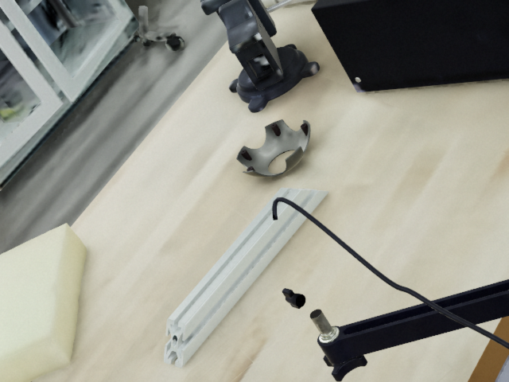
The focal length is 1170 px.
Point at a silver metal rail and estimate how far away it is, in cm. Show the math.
Position in the image: (192, 326)
Edges: (163, 356), (304, 188)
Apparent span = √((304 − 163)² + (356 − 188)²) = 219 px
Physical span ≈ 27.1 cm
Distance = focal length × physical span / apparent span = 1170 × 27.1 / 219 = 144.8 cm
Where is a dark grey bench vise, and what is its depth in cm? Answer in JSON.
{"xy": [271, 80], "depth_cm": 175.3}
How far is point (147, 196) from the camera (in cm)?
173.7
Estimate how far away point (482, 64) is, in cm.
148.4
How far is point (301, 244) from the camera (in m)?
1.437
